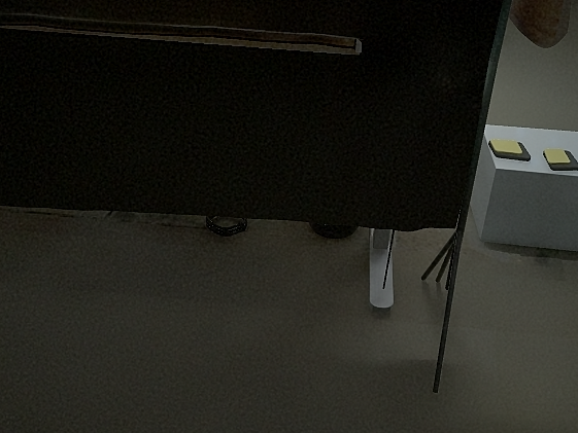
Q: Of the point at (279, 233) and the point at (461, 387), which is a longer way from the camera?
A: the point at (279, 233)
Q: How much distance separates the camera from the point at (218, 79)?
A: approx. 2.05 metres
Q: I want the one farther from the camera, the point at (33, 72) or the point at (498, 147).
A: the point at (498, 147)
Q: Need depth of the point at (154, 329) from the camera.
A: approx. 2.45 metres
